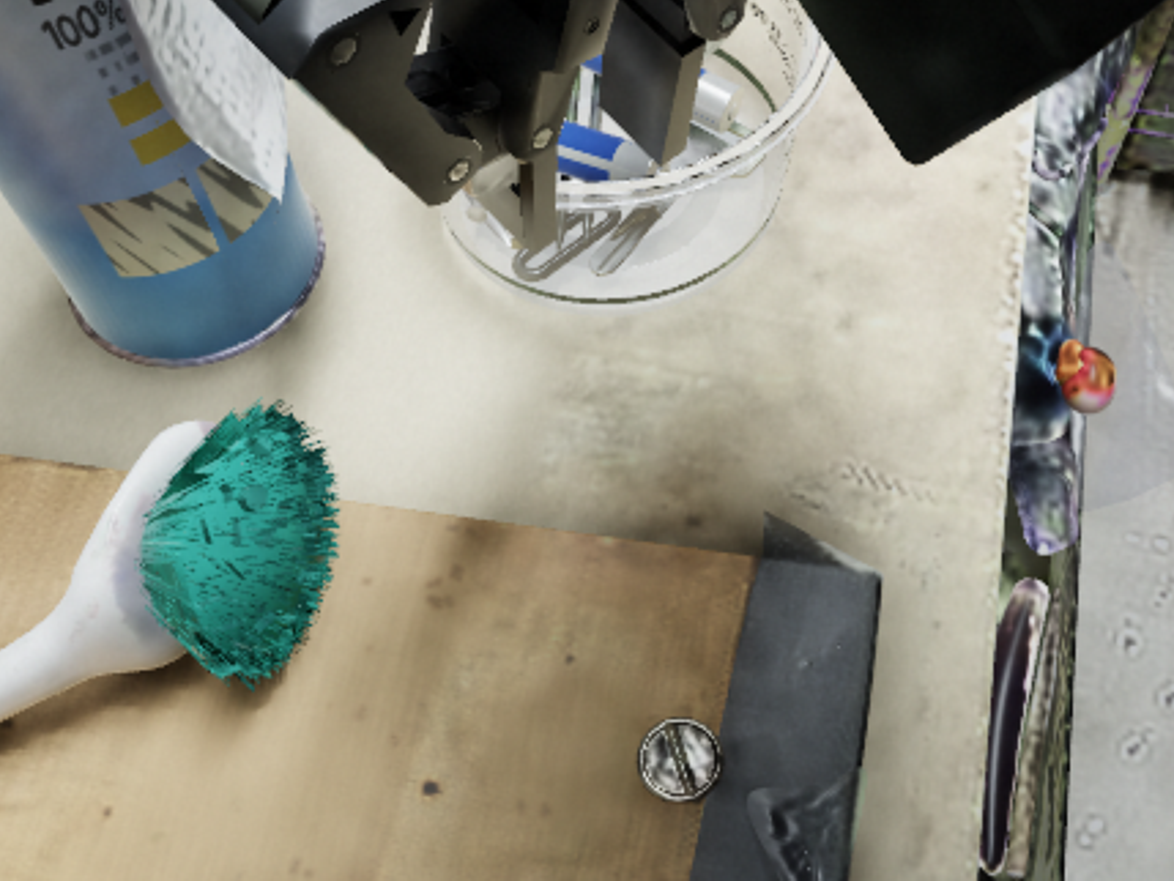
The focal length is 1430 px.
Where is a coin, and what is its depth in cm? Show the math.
Pixel: (685, 770)
Opposite edges: (637, 760), (724, 760)
Size in pixels = 724 - 637 = 87 px
Actual size ≈ 1.8 cm
Depth = focal length * actual size / size in pixels = 1430 * 1.8 / 87 = 29.6 cm
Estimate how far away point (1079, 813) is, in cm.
120.8
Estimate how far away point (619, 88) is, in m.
0.30
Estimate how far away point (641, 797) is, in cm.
29.1
